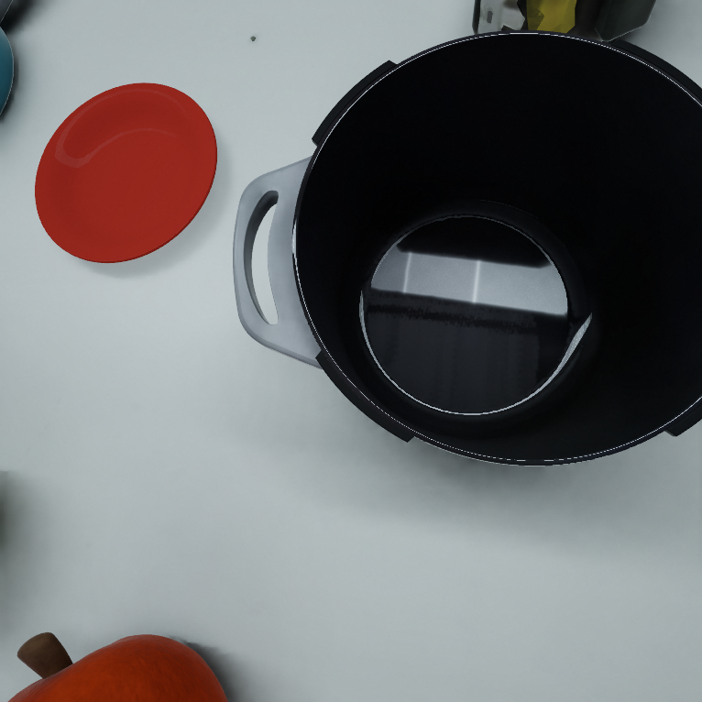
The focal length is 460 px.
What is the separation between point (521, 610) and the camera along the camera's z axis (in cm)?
17.2

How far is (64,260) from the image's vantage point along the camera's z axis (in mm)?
237

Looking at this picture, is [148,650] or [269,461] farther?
[269,461]

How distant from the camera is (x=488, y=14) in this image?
199 millimetres

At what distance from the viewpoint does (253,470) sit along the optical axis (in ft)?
0.653

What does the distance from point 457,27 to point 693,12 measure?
0.104 meters

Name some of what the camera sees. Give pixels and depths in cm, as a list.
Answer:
- red plate [148,192]: 23.2 cm
- black saucepan [414,269]: 19.6 cm

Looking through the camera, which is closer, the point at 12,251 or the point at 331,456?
the point at 331,456

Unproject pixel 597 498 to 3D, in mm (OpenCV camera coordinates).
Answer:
(94, 56, 175)

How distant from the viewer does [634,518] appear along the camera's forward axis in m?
0.172

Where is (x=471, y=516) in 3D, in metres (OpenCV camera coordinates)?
(0.047, 0.065, 0.181)

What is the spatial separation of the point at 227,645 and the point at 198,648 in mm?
13

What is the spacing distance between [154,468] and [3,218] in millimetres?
165

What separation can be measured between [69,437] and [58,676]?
0.337ft

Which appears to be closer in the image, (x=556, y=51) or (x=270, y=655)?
(x=556, y=51)

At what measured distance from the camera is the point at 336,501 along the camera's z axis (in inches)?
7.51

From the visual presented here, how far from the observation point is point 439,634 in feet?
0.573

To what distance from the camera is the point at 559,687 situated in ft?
0.542
